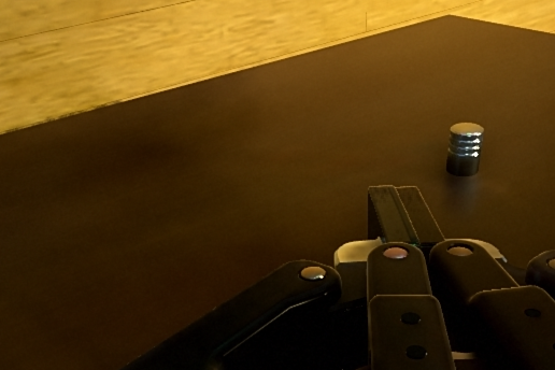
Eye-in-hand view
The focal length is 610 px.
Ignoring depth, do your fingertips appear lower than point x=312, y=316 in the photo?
no
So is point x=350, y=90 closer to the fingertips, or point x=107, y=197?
point x=107, y=197
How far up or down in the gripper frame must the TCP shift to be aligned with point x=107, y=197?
down 0.012 m
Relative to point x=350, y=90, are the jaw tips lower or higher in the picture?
lower
